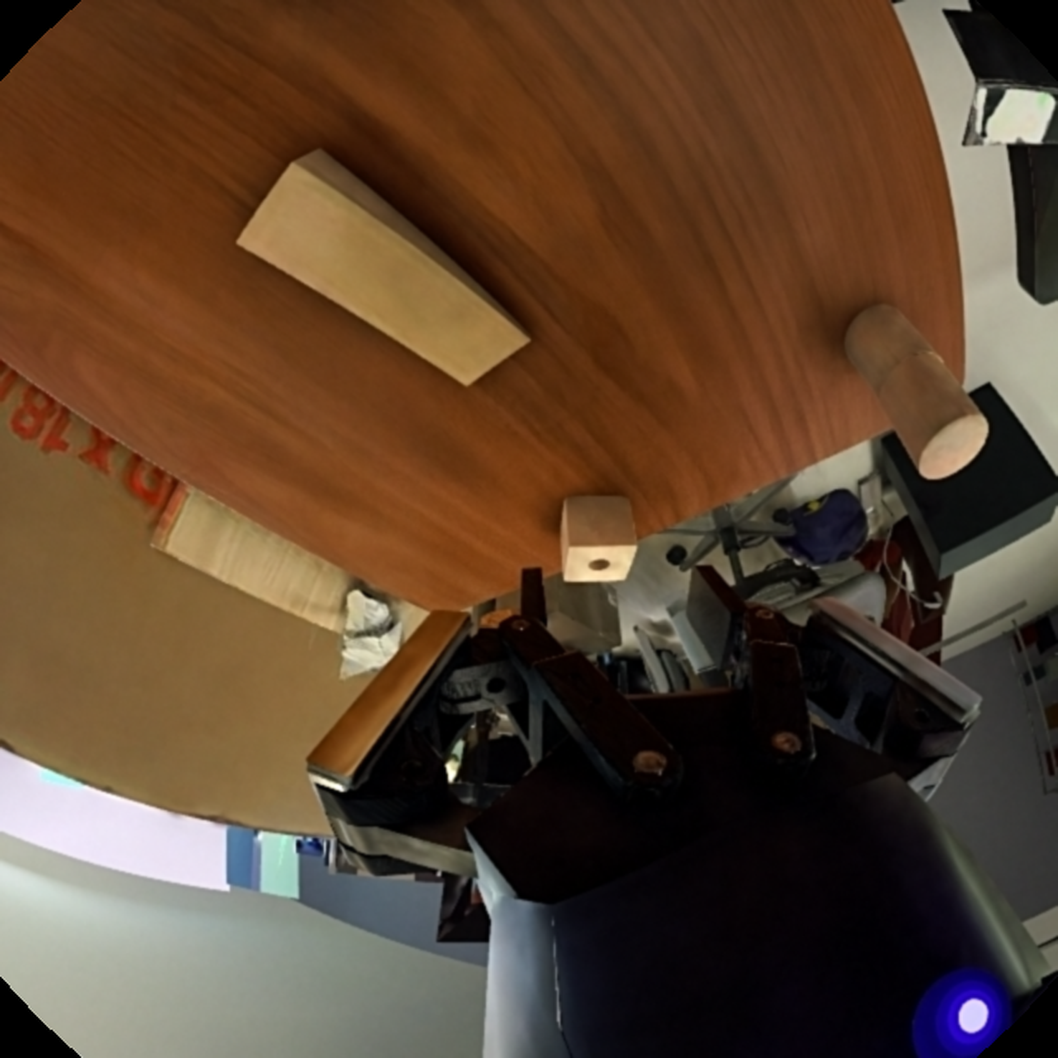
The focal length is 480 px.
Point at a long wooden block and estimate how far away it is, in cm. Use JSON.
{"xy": [458, 323], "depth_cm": 13.5}
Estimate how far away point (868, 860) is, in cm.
2.9
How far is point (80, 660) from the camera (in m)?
0.155
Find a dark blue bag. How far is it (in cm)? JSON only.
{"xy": [825, 526], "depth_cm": 135.0}
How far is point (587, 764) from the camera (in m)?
0.077
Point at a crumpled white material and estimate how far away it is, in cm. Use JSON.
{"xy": [381, 640], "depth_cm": 30.0}
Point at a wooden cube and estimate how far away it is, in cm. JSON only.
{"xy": [592, 539], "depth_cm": 20.0}
